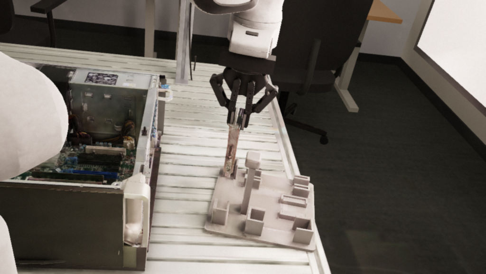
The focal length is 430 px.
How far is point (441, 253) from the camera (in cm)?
206.2
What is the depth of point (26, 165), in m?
0.40
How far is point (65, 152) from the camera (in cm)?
92.6
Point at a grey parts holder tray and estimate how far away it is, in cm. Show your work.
Pixel: (272, 210)
Endpoints: (214, 189), (314, 208)
Span in the image = √((314 − 214)² + (208 − 189)²) = 102 px
Real span ≈ 22.0 cm
Distance = focal length × real span ÷ span in the image = 430 × 22.0 ÷ 102 = 92.7 cm
